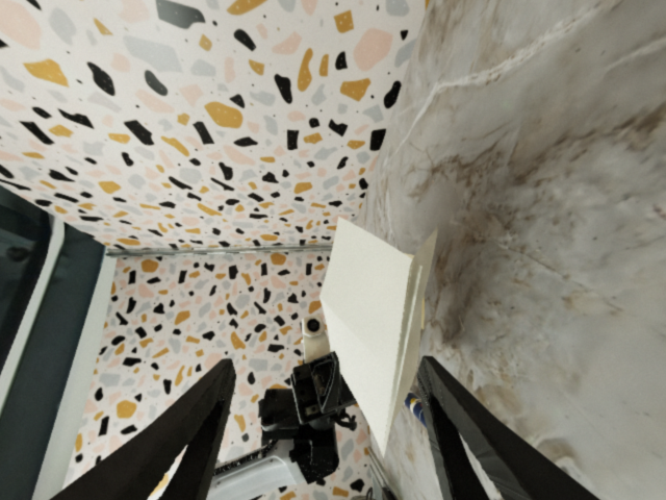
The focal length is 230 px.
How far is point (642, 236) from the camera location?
0.377 feet

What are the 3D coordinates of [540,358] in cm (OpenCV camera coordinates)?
(15.4, 8.2, 16.5)

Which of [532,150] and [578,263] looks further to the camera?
[532,150]

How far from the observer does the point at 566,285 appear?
149mm

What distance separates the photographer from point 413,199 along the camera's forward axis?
14.54 inches

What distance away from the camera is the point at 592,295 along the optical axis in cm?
13.5

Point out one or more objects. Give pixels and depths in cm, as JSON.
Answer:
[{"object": "letter", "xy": [370, 333], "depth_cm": 18.5}]

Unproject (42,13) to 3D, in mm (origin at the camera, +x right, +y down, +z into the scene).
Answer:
(-390, -314, 338)

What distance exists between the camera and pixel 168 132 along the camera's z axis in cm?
50.5

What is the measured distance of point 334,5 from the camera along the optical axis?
13.52 inches

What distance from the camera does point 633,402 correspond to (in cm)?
11.6

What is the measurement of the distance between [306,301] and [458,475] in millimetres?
884

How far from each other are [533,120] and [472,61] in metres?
0.109

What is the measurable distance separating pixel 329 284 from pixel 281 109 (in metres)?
0.395

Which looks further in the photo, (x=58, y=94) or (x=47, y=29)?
(x=58, y=94)

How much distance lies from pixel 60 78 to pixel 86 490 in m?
0.630

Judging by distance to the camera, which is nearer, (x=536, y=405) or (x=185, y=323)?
(x=536, y=405)

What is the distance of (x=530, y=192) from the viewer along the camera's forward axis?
0.574 ft
